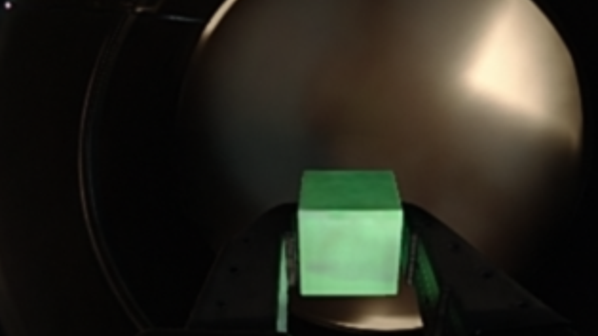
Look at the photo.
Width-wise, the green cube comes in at 2.0 centimeters.
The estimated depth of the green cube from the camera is 9.9 centimeters.
